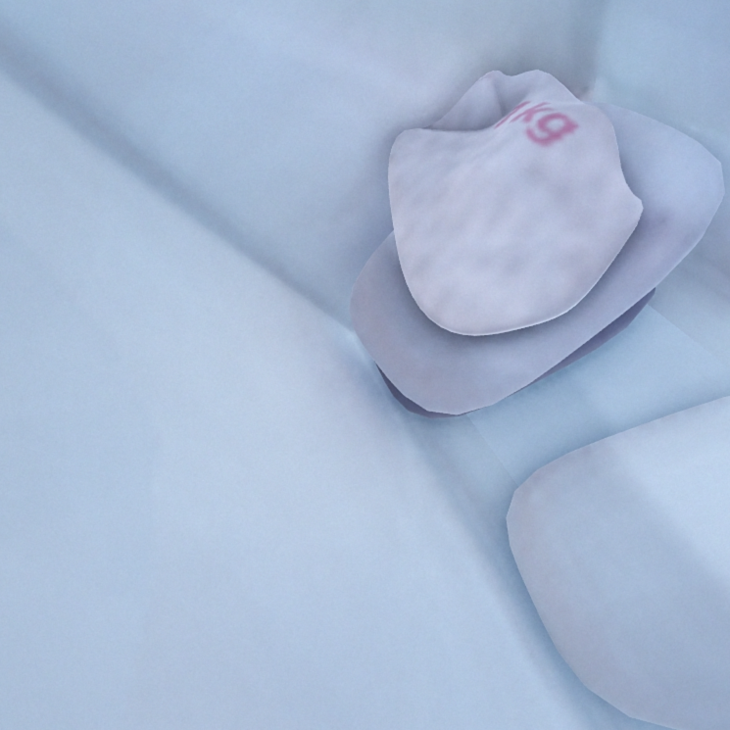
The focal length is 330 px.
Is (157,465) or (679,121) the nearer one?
(157,465)

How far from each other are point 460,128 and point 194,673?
24.6 cm

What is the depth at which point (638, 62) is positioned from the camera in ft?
0.62

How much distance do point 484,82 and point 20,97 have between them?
0.670 ft

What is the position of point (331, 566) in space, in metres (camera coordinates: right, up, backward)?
(-0.010, -0.058, -0.093)

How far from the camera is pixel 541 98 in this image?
0.16 m

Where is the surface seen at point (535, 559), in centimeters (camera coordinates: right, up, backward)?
(9.2, -10.6, -17.7)

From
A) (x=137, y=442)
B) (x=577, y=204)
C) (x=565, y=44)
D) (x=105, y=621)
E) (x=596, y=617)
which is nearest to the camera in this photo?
(x=105, y=621)

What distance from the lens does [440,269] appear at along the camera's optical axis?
0.15 metres

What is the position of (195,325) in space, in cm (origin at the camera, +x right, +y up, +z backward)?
(-6.0, 1.4, -11.5)

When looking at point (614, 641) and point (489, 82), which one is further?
point (489, 82)

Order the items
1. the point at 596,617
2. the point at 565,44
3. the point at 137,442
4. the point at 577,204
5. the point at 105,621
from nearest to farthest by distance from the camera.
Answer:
1. the point at 105,621
2. the point at 137,442
3. the point at 577,204
4. the point at 596,617
5. the point at 565,44

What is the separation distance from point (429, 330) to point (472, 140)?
0.10m

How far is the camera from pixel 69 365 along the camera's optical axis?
65mm

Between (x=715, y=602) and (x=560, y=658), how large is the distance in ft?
0.30

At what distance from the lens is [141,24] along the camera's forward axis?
12.7cm

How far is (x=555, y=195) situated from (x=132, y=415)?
6.49 inches

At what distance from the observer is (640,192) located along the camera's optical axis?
0.504 feet

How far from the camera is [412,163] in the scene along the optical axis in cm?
17.5

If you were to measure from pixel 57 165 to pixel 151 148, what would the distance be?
5.9 centimetres

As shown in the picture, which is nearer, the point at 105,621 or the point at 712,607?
the point at 105,621

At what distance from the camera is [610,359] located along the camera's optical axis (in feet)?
0.77

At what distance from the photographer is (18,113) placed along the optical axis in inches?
4.20
